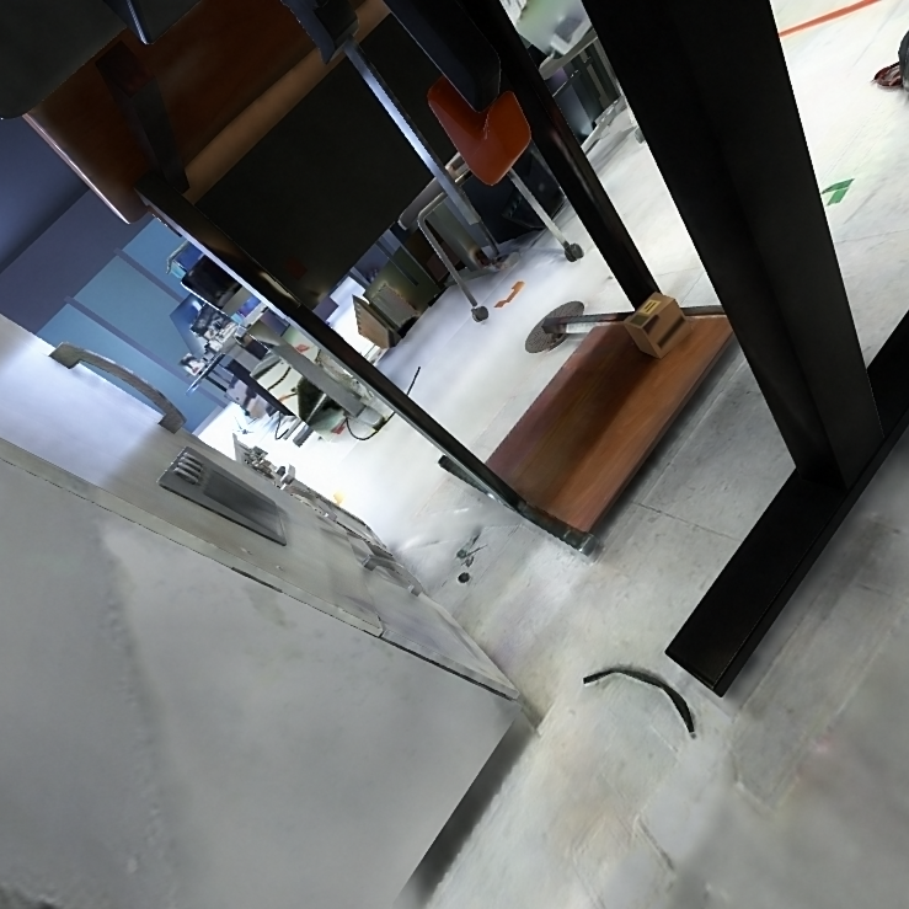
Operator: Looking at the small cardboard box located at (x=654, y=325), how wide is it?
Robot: 4.0 inches.
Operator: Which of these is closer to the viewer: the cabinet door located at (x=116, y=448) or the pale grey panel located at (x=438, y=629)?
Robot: The cabinet door.
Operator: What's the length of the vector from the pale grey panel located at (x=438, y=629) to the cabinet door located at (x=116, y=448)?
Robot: 15.3 inches.
